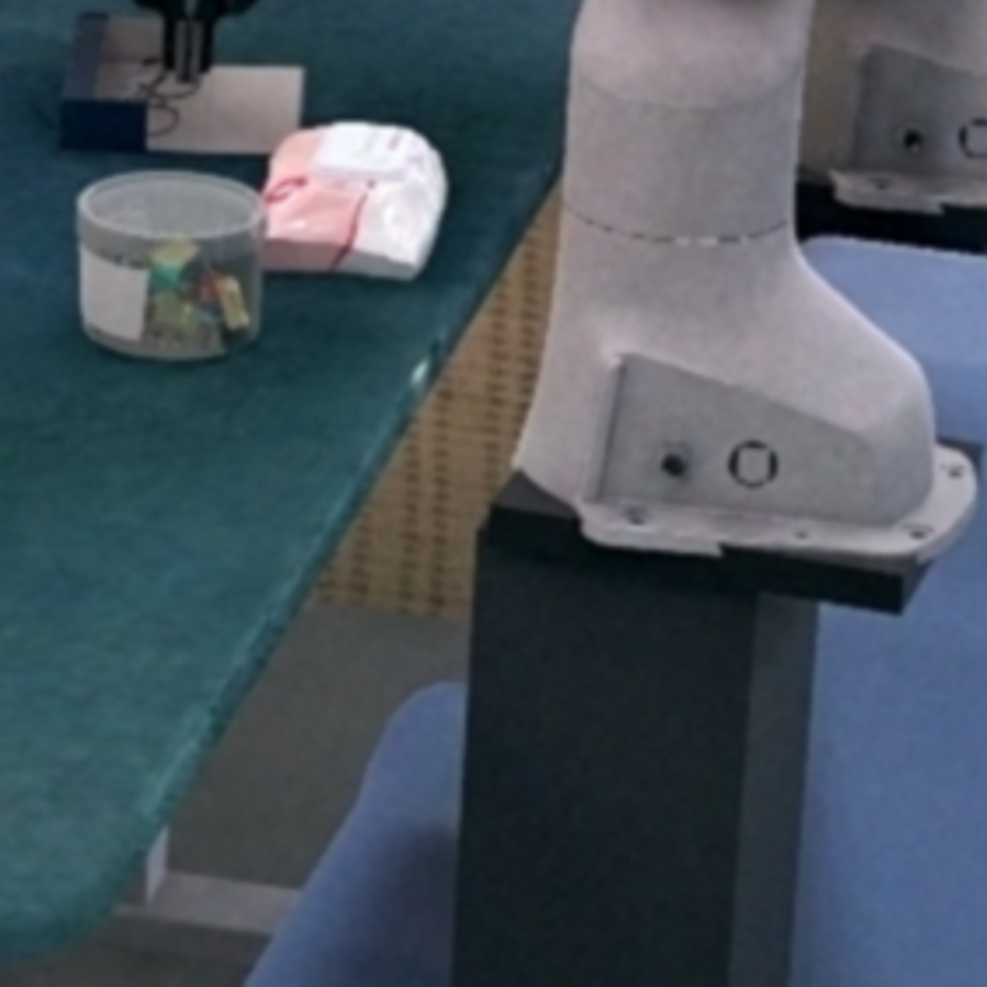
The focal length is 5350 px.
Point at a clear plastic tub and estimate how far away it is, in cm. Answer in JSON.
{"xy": [176, 327], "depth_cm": 271.9}
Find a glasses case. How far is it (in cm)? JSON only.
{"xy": [208, 124], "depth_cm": 306.1}
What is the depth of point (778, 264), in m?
2.534
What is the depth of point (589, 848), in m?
2.595
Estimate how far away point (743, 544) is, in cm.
250.9
